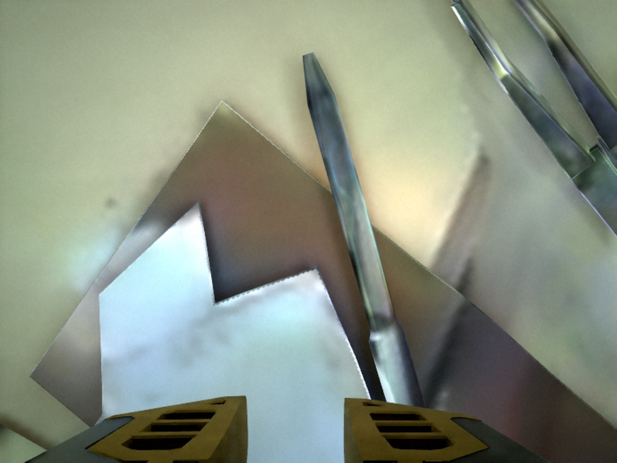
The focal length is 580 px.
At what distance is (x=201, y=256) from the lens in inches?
6.24

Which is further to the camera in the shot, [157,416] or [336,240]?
[336,240]

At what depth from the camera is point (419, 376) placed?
175 millimetres

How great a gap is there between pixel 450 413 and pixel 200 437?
0.172ft

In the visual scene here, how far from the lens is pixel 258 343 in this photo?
0.165 m

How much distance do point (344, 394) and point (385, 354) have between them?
0.018m

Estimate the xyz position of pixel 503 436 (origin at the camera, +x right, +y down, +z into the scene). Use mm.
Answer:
(33, 35, 98)

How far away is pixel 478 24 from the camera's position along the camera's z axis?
0.466ft

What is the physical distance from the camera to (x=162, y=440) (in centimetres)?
9.9

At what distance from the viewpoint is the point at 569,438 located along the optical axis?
182mm

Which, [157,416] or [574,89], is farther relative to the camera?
[574,89]

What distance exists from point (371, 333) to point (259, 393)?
37 mm

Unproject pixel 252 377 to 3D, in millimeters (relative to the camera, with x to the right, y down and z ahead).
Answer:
(-16, 42, 166)

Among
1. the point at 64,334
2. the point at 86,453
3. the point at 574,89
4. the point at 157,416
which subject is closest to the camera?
the point at 86,453

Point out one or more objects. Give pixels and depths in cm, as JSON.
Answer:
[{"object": "metal thread snips", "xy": [595, 177], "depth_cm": 15.5}]

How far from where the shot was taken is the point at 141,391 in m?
0.163

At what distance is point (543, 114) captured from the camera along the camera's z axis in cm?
14.7

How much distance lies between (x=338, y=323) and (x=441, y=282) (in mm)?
32
